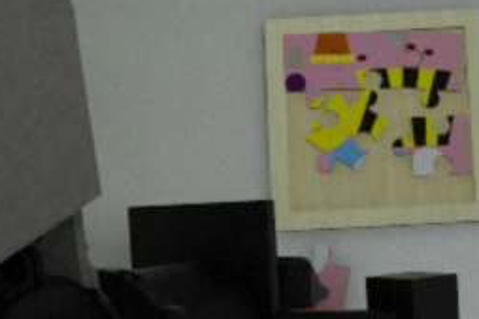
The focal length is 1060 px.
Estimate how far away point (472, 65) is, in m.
0.524
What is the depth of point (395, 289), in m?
0.368
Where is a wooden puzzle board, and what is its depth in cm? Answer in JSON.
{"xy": [357, 191], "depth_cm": 51.7}
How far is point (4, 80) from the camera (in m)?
0.268
